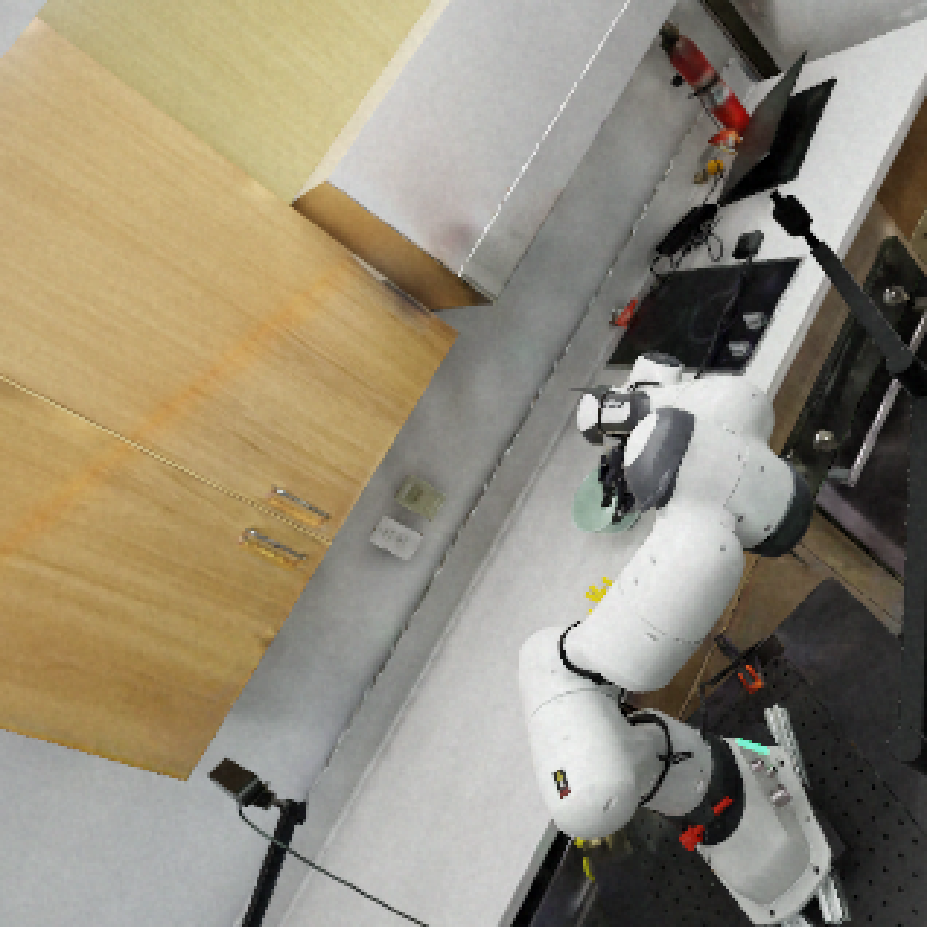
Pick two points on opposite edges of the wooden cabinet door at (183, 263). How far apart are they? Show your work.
Physical size ~ 45.0 cm
Opposite edges: (74, 410), (250, 175)
Size in pixels = sqrt((250 - 74)**2 + (410 - 175)**2) = 294 px
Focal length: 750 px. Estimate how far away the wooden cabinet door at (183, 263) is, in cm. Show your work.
Distance from the camera = focal length * physical size / size in pixels = 750 * 45.0 / 294 = 114.8 cm
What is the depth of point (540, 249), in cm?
189.5
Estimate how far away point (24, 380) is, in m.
1.073
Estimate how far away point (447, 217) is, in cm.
114.1
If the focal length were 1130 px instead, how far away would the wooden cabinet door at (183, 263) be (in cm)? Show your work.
Distance from the camera = focal length * physical size / size in pixels = 1130 * 45.0 / 294 = 173.0 cm
